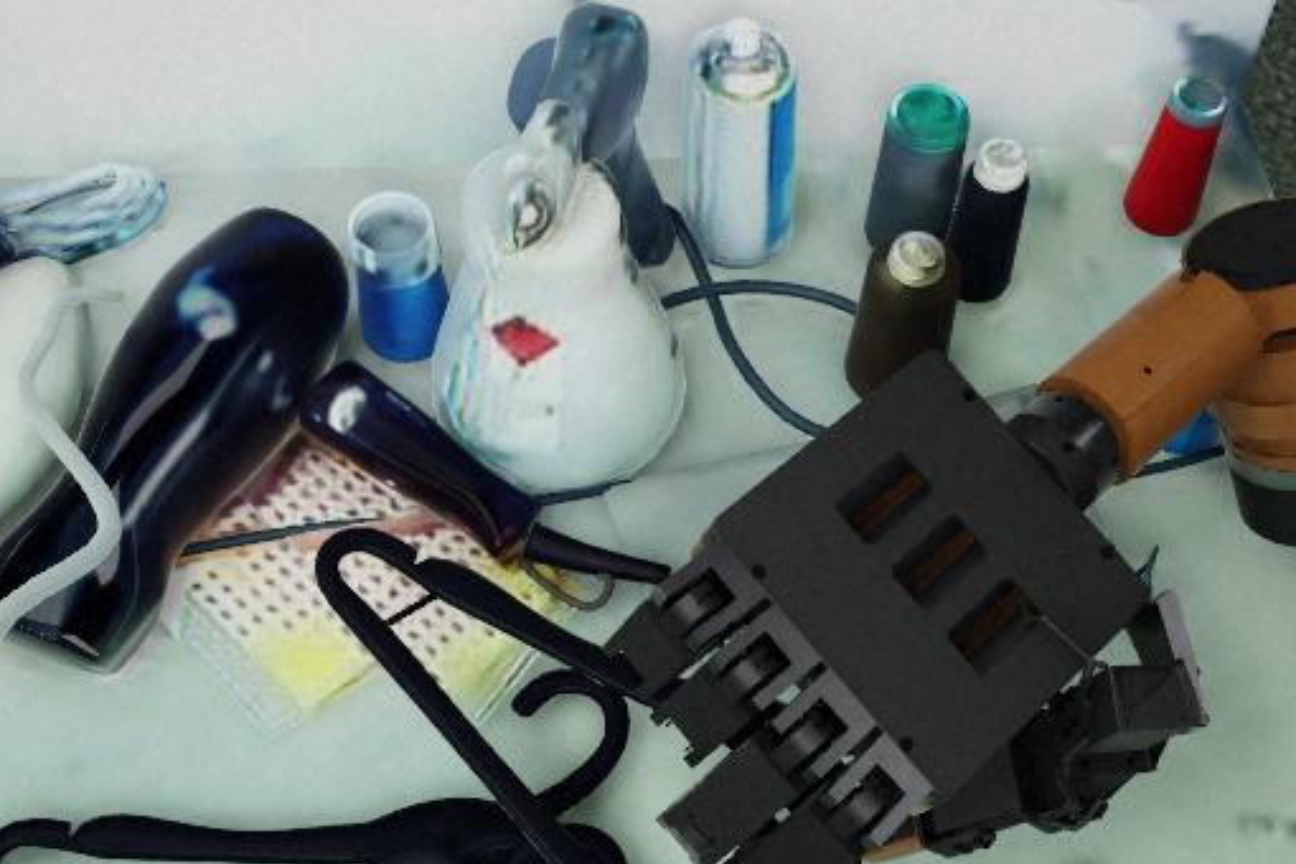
breadth of the spray can located at (730,163): 55 mm
further back: the hair dryer located at (217,336) or the black hanger located at (578,862): The hair dryer
